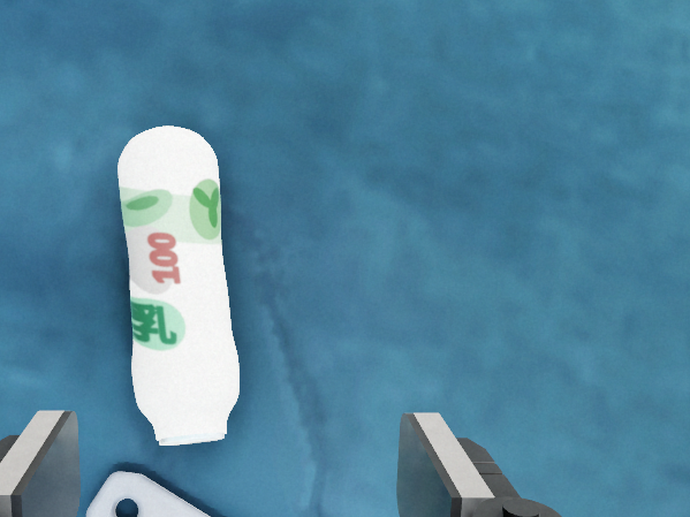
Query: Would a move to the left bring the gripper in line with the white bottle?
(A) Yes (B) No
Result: A
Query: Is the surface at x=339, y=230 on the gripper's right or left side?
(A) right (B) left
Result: A
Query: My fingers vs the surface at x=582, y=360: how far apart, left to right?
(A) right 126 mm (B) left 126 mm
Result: A
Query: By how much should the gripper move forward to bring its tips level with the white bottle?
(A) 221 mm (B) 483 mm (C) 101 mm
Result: C
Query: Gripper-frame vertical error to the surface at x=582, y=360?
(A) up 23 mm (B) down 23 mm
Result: B
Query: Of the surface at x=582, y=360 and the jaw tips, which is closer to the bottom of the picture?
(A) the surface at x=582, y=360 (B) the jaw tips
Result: B
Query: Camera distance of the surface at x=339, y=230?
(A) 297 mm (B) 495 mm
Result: A
